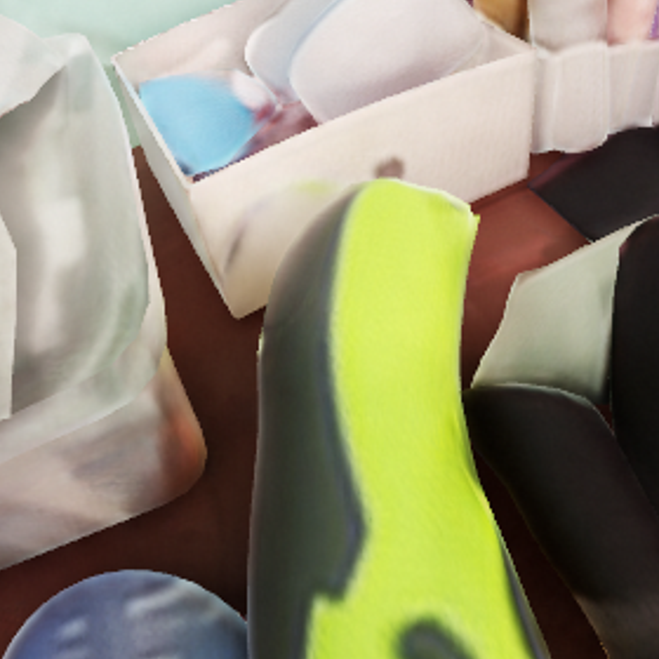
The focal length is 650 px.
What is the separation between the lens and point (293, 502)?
0.104 meters

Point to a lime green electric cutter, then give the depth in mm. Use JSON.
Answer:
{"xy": [358, 615], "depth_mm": 88}

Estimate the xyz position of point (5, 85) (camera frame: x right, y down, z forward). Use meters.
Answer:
(-0.071, -0.053, 0.124)

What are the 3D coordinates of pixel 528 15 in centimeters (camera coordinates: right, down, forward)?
(5.7, -10.0, 18.2)

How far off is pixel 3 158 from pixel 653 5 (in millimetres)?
182

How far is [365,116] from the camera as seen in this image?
0.497ft

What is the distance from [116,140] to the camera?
0.130 metres

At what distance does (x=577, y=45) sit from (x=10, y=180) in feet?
0.500

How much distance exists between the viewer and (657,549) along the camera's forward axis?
0.097m

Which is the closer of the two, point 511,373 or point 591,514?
point 591,514

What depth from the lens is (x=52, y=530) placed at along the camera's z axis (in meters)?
0.135

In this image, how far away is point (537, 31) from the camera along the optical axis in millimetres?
174

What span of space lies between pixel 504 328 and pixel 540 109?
80mm

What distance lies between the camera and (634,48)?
0.581ft

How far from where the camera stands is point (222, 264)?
0.524 ft

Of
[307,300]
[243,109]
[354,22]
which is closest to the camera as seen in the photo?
[307,300]

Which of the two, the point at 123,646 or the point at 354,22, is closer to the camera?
the point at 123,646

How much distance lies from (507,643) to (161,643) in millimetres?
71
